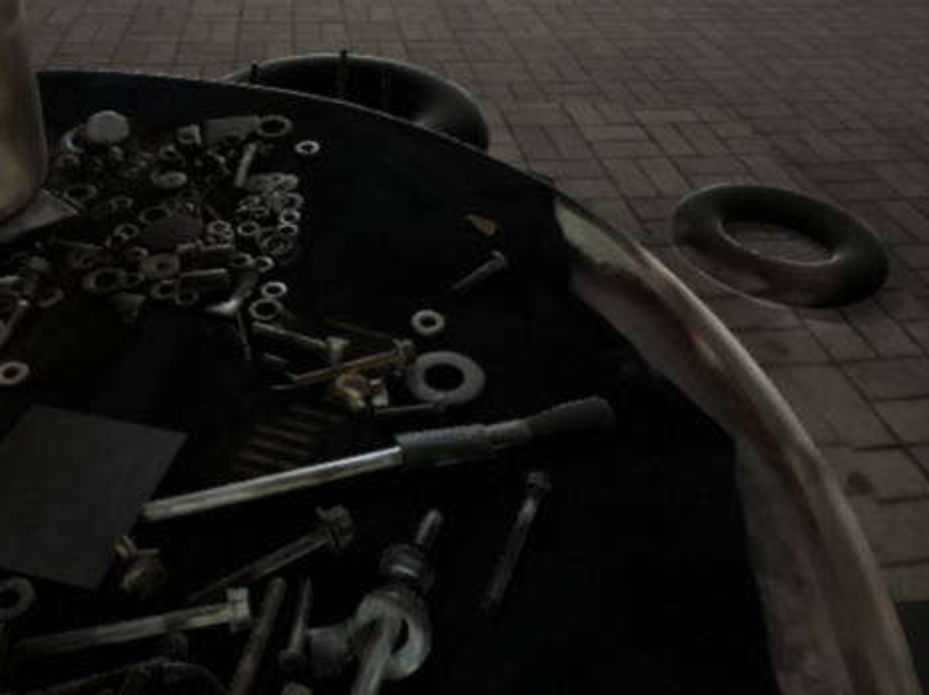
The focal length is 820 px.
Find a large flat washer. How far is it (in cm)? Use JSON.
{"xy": [417, 369], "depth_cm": 30.1}
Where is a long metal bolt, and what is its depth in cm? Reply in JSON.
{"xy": [387, 602], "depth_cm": 20.9}
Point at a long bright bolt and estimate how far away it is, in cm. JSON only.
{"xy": [242, 610], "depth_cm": 21.2}
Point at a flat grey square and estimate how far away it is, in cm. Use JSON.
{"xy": [68, 466], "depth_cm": 25.8}
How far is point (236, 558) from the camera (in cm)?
23.6
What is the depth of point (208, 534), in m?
0.242
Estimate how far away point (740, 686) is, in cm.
20.7
